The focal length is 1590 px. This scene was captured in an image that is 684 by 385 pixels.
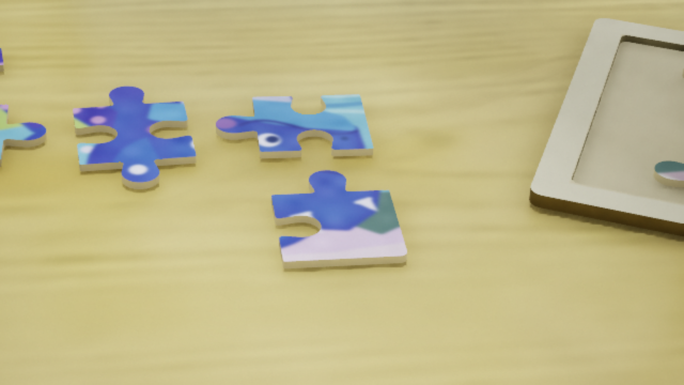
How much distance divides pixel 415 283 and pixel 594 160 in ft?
0.231

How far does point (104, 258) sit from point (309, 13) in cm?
13.5

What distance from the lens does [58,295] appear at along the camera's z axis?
0.355m

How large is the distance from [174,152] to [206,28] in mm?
73

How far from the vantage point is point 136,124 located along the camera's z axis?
1.355ft

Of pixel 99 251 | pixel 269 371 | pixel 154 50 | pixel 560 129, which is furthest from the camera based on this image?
pixel 154 50

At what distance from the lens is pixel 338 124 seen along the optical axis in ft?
1.368

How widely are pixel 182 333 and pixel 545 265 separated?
0.288 ft

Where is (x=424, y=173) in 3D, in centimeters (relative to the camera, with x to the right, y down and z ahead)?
(2.1, -0.5, 40.4)

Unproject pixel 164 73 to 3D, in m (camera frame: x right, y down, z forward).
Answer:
(-0.049, -0.033, 0.442)

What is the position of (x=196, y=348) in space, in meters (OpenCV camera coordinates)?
(-0.031, 0.033, 0.342)

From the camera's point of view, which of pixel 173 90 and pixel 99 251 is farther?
pixel 173 90

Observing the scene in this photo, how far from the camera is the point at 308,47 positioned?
1.501 feet

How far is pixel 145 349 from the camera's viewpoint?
34.1cm

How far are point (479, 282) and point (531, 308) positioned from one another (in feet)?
0.047

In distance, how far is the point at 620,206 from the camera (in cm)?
38.6

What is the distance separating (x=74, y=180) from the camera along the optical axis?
395 millimetres

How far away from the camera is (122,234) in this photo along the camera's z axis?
37.6 cm

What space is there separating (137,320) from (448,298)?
0.070 metres

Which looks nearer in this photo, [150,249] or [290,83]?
[150,249]

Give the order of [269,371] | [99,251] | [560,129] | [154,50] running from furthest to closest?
[154,50], [560,129], [99,251], [269,371]

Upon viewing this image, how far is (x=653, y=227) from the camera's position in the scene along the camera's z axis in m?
0.384
